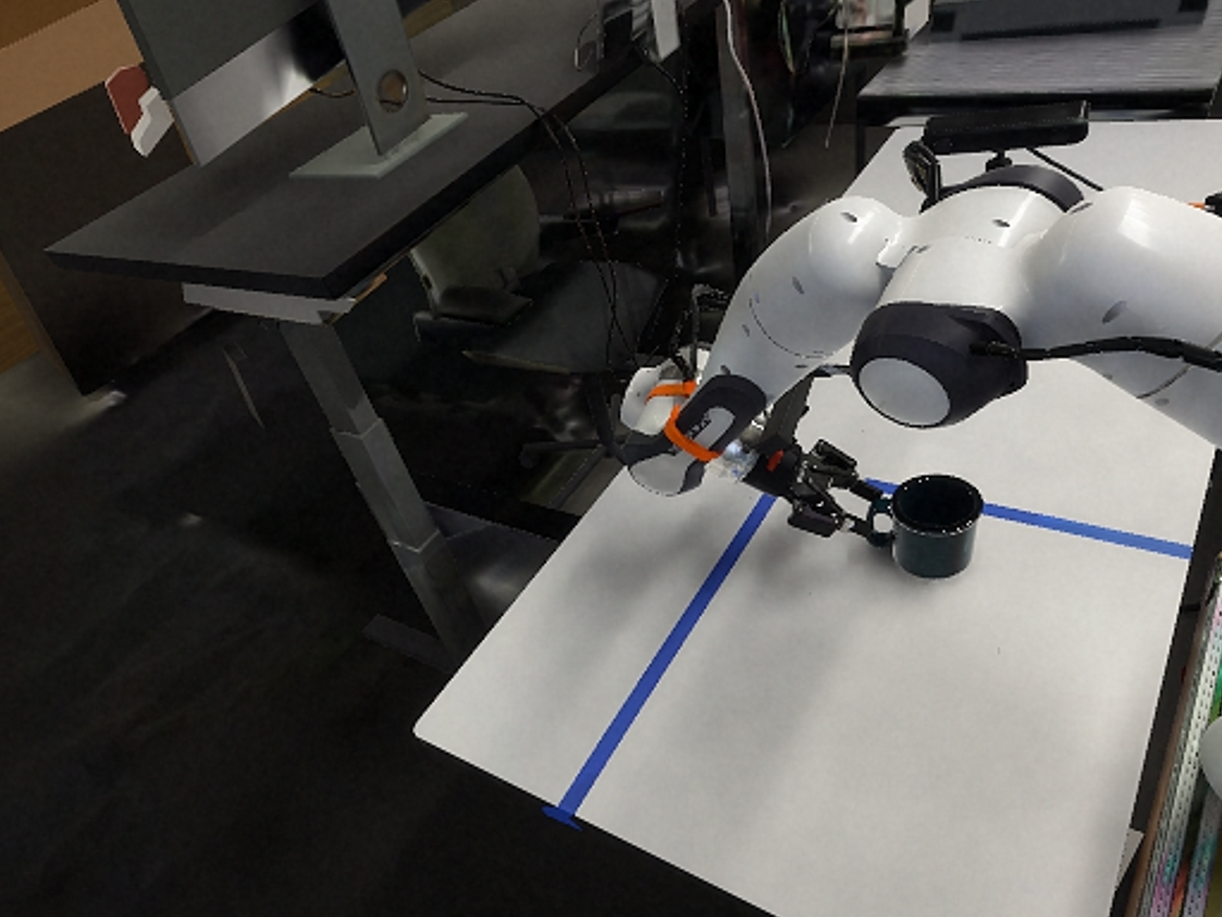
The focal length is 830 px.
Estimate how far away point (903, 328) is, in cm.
56.8
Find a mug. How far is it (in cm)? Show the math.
Location: (934, 536)
Opposite edges: (911, 572), (932, 475)
Span in pixels = √((932 − 911)² + (572 − 475)²) = 99 px
Actual span ≈ 12.6 cm
Depth = focal length × actual span ÷ span in pixels = 830 × 12.6 ÷ 99 = 105.6 cm
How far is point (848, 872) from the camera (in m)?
0.819
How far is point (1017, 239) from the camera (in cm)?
57.5
